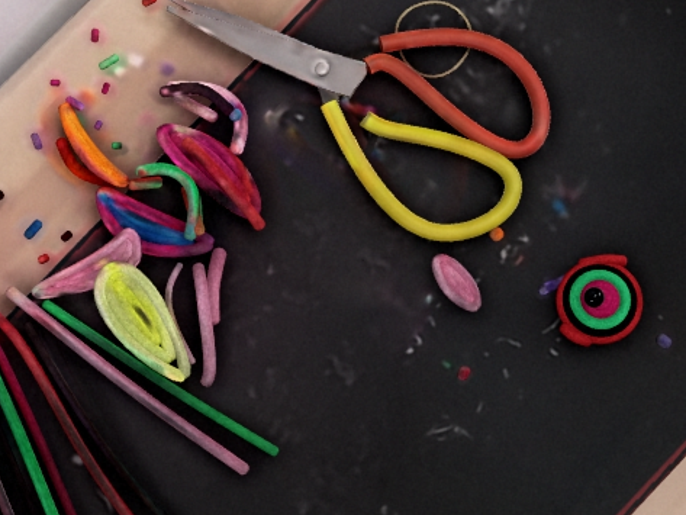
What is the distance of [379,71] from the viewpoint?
2.074 metres

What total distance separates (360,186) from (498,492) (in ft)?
0.551

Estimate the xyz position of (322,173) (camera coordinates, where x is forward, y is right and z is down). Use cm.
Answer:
(206.2, -1.0, -4.2)

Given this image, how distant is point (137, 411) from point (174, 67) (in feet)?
0.580

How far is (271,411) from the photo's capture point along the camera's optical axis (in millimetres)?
2033

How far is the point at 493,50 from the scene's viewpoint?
2.066 m

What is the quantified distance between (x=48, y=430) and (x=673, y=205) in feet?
1.075

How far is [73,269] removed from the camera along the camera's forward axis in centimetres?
204.6

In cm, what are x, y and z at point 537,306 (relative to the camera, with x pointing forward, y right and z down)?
(204.5, 9.6, 2.4)

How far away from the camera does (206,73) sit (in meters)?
2.078

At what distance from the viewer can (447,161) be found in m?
2.063

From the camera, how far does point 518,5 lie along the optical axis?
81.95 inches

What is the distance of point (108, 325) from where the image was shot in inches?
80.33

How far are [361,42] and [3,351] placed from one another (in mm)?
236
